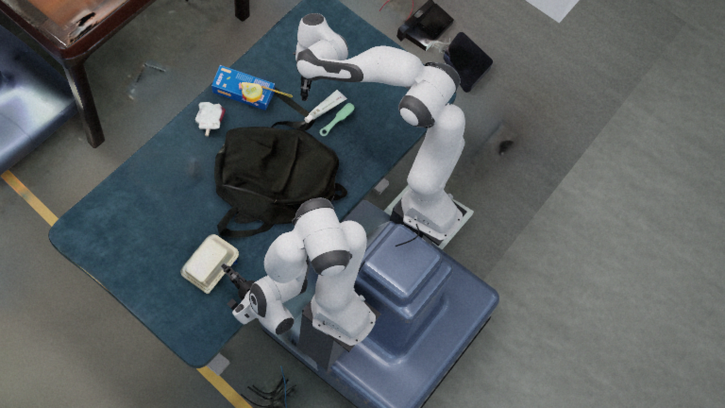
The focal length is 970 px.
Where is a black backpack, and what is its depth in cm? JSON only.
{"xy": [286, 161], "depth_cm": 343.4}
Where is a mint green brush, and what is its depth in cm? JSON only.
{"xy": [340, 116], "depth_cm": 355.9}
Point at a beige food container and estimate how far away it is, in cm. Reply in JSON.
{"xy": [199, 263], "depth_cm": 321.7}
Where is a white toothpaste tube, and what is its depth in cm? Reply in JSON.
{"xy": [326, 105], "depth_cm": 357.4}
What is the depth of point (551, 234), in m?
4.286
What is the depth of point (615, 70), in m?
4.697
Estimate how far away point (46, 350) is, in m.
3.857
